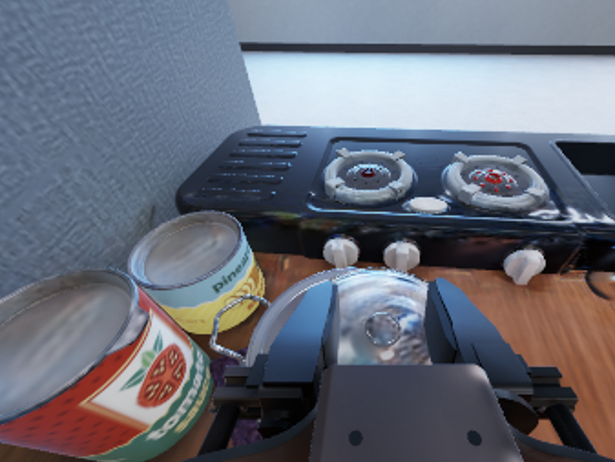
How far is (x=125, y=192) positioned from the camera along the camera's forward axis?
0.868ft

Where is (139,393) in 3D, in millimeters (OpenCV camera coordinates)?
(-67, 71, 133)

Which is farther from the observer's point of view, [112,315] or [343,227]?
[343,227]

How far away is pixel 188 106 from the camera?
13.05 inches

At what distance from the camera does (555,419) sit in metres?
0.056

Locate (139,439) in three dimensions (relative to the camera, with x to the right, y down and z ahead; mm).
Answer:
(-73, 99, 144)

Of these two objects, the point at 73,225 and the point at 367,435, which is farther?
the point at 73,225

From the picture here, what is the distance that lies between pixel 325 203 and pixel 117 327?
0.497 feet

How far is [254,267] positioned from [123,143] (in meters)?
0.149

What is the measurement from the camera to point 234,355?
0.150 m

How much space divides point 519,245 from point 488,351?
15.5 centimetres

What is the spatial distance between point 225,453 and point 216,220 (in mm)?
173

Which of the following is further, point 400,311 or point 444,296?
point 400,311

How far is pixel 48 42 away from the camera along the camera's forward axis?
0.216 metres

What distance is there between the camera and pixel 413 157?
0.876ft

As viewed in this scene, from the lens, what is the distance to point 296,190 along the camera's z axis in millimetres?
249

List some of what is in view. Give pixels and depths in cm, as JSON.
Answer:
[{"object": "black toy stove", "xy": [305, 187], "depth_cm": 25.1}, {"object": "pineapple can", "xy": [199, 260], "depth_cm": 19.5}, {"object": "stove knob", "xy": [334, 247], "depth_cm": 20.8}]

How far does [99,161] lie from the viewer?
24.5 centimetres
